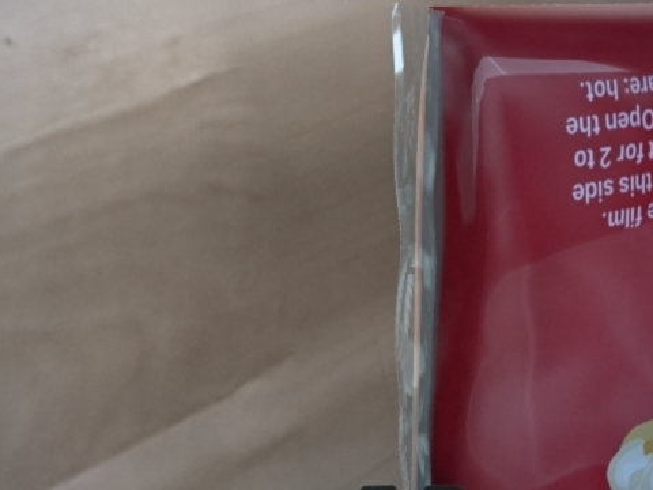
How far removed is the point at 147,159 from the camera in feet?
0.455

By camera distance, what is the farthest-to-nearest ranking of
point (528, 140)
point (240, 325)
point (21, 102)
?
point (240, 325), point (21, 102), point (528, 140)

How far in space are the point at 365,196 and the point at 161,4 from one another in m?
0.046

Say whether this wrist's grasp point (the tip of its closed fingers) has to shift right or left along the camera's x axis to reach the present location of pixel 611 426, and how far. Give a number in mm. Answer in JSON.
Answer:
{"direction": "right", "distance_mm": 24}

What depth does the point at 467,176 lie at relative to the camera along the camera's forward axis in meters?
0.098

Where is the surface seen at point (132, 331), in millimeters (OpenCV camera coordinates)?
(-27, 12, 142)

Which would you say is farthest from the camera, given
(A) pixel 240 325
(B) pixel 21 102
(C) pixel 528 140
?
(A) pixel 240 325

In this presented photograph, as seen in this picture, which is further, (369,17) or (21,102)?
(369,17)

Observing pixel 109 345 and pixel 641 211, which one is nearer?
pixel 641 211

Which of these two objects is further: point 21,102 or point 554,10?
point 21,102

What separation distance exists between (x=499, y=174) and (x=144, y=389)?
0.069 m

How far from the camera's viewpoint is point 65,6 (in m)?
0.128

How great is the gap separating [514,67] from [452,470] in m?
0.042

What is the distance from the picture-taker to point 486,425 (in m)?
0.107

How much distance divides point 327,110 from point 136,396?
51mm

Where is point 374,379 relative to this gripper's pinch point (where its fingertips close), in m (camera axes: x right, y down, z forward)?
(0.000, -0.008, 0.062)

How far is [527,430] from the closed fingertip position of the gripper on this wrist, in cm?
1.7

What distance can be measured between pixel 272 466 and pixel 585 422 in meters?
0.062

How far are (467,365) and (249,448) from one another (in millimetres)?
63

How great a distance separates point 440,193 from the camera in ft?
0.328

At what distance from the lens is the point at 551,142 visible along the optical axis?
101 mm

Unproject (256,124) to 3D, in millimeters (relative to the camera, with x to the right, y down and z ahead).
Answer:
(-10, -18, 148)

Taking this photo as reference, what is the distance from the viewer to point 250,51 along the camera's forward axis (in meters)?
0.145

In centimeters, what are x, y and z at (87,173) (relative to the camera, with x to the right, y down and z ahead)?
(-3.2, -1.0, 13.4)

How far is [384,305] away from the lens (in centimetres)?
16.8

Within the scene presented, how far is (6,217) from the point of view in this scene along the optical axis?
0.129 meters
